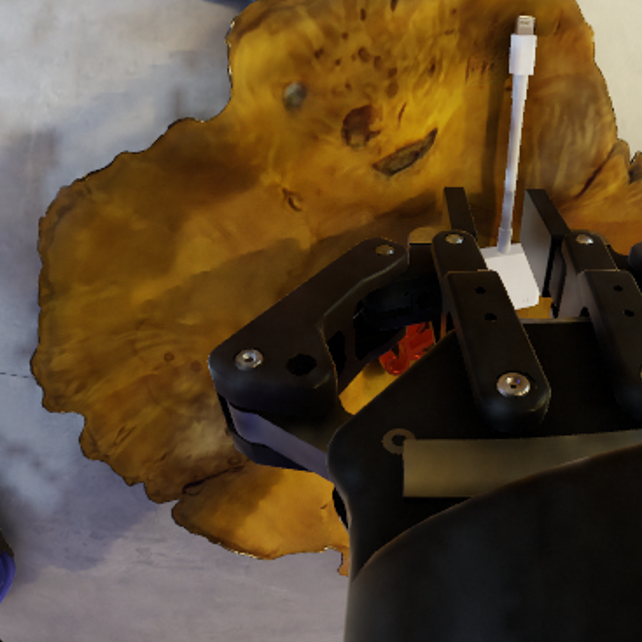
Which is farther from the spot the photo was taken from, the surface at (571, 495) or the surface at (333, 296)?
surface at (333, 296)
The surface at (67, 83) is how far from the camera? Answer in inches. Roughly is fine. Leave out the unit.
6
Distance to the surface at (504, 42) exceeds distance to the surface at (602, 305) by how much? Answer in inches. Roughly is fine. Leave out the unit.
2
How much distance separates the camera from the surface at (513, 30)? Answer in inches. Roughly is fine. Leave out the unit.
5
For the log: distance between the surface at (513, 30) and the surface at (571, 495)? Answer in inches. Roughly is fine. Leave out the unit.
6
Estimate the distance from the camera to the surface at (132, 327). Answer in inches. Roughly is fine. Leave out the unit.
6
Between the surface at (67, 83) and the surface at (504, 42), how far is it? Answer in inches. Roughly is fine. Leave out the unit.
6
